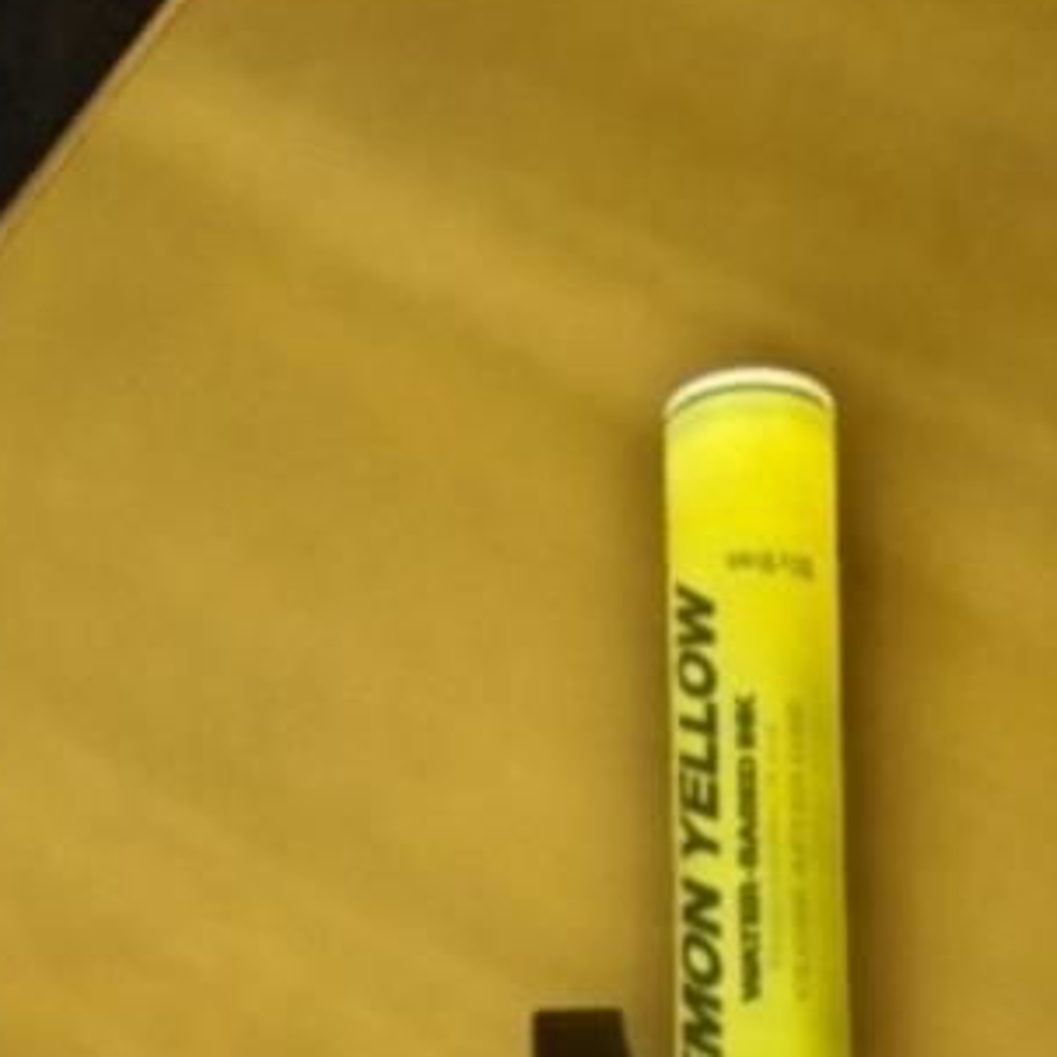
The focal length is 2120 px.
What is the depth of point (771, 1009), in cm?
20.2
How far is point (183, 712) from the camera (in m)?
0.23
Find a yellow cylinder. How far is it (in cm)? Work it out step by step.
Pixel: (768, 932)
Edges: (672, 801), (842, 799)
Size in the image = √((842 - 672)² + (801 - 799)²) = 170 px
Real size ≈ 1.7 cm
Distance from the camera = focal length · real size / size in the image = 2120 · 1.7 / 170 = 21.2 cm
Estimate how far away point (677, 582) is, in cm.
22.4
